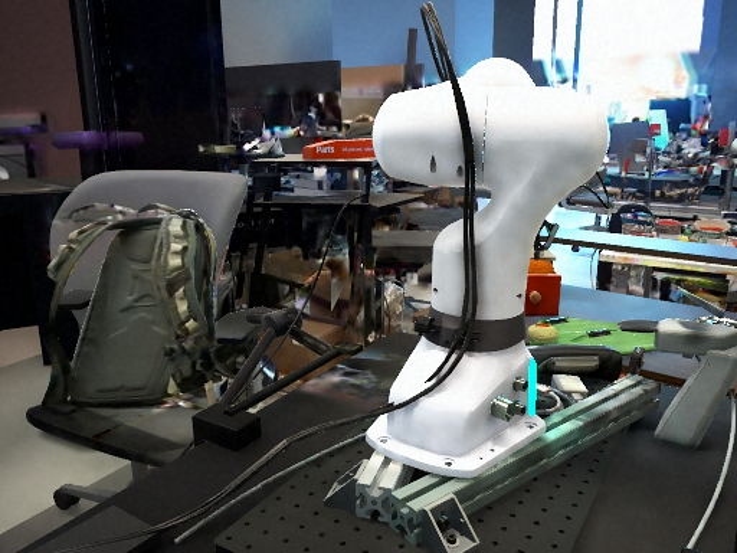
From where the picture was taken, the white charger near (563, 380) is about 0.94 m away.
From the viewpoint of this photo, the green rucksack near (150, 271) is 1.58 m away.
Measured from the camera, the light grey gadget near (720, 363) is 0.79 m away.
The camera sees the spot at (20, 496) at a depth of 1.99 m.
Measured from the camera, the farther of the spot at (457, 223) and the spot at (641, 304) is the spot at (641, 304).
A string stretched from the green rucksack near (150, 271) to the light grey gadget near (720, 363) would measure 1.26 m.
